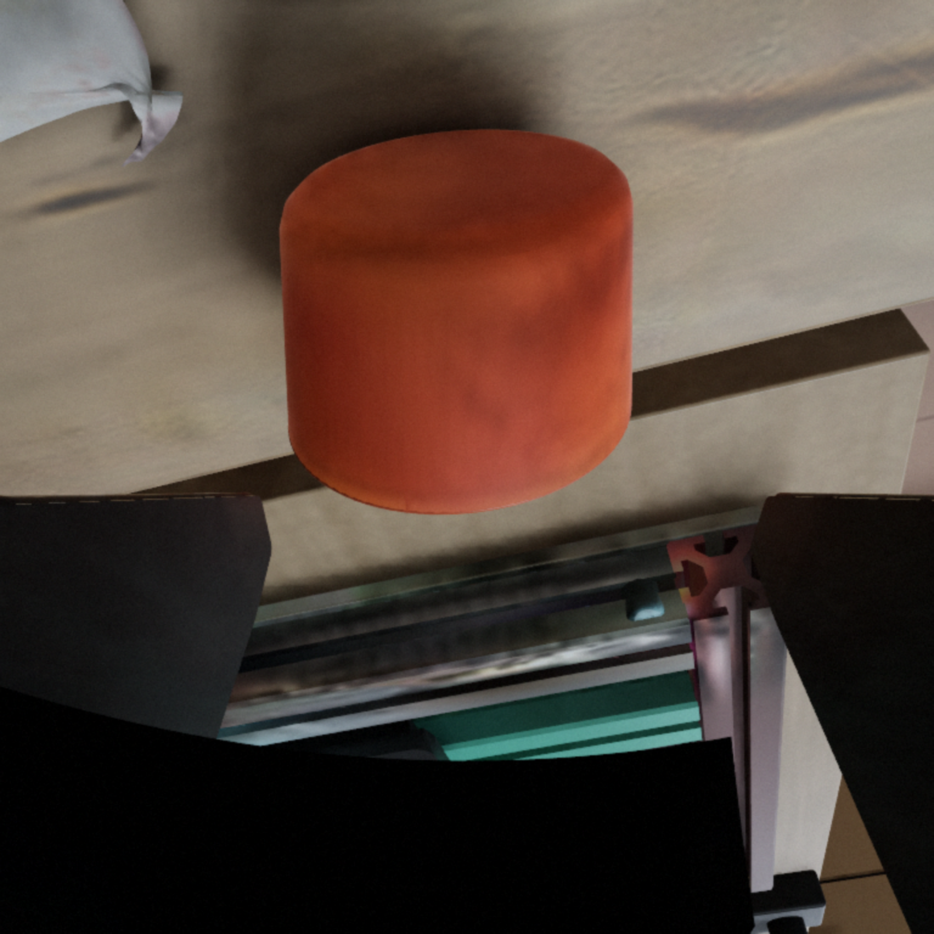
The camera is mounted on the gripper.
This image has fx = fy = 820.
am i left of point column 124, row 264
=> nope
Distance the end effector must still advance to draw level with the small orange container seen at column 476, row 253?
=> Looks like 26 mm.
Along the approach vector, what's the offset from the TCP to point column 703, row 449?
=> 161 mm in the pointing direction.
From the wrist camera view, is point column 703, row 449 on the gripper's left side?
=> nope
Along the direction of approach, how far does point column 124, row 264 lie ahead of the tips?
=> Roughly 86 mm.
